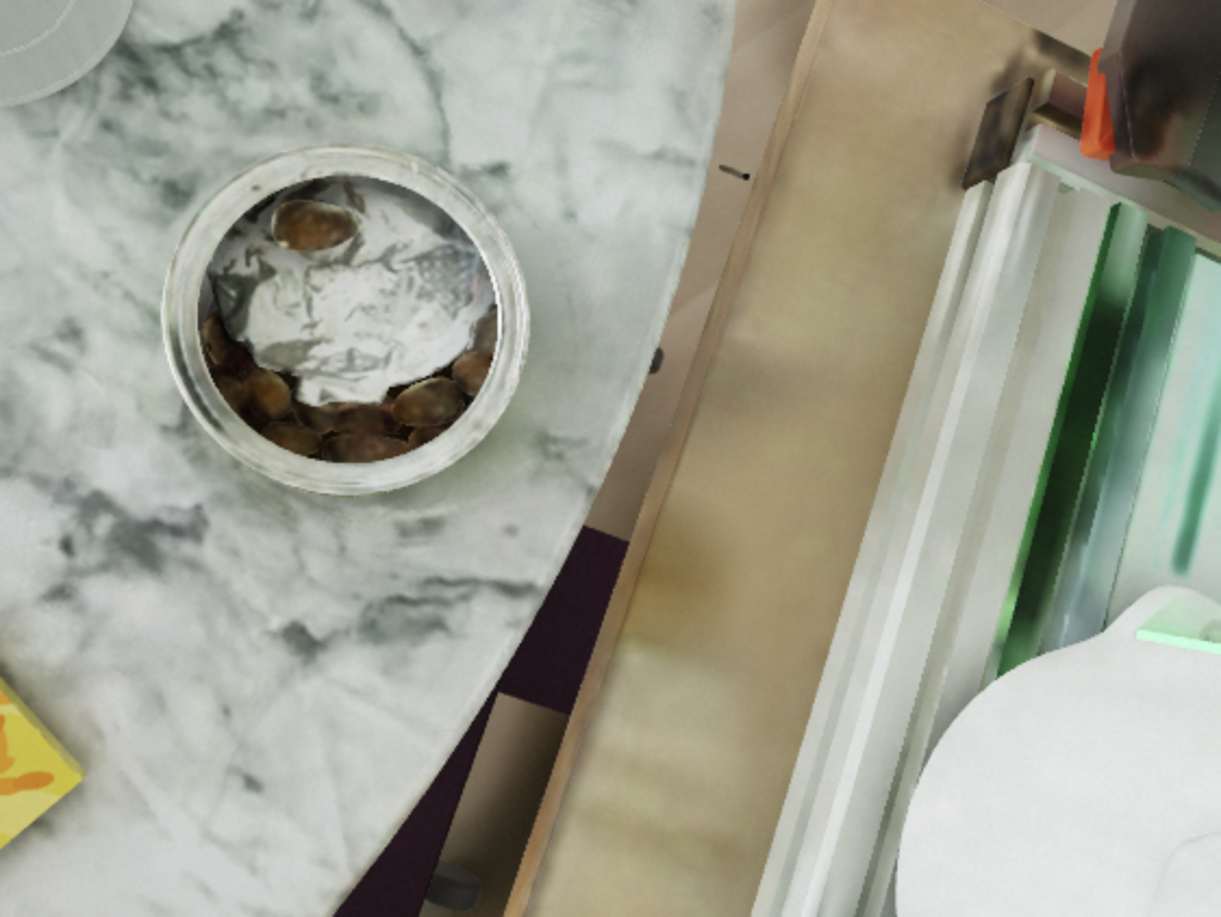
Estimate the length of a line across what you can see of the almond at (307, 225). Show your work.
Real size ≈ 2.1 cm
Opposite edges: (271, 225), (357, 225)
Apparent size = 357 − 271 = 86 px
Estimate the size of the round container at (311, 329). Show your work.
Real size ≈ 8.4 cm
Opposite edges: (217, 190), (473, 446)
Apparent size = √((473 − 217)² + (446 − 190)²) = 362 px
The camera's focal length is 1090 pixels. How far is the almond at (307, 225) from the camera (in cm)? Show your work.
Depth = focal length × real size ÷ apparent size = 1090 × 2.1 ÷ 86 = 26.6 cm
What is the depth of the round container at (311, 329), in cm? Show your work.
Depth = focal length × real size ÷ apparent size = 1090 × 8.4 ÷ 362 = 25.3 cm
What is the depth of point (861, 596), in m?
0.362
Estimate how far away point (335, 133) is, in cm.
32.2
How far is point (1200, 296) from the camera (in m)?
0.387
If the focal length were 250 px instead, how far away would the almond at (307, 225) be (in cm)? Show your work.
Depth = focal length × real size ÷ apparent size = 250 × 2.1 ÷ 86 = 6.1 cm
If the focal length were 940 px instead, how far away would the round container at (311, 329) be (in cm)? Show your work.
Depth = focal length × real size ÷ apparent size = 940 × 8.4 ÷ 362 = 21.8 cm
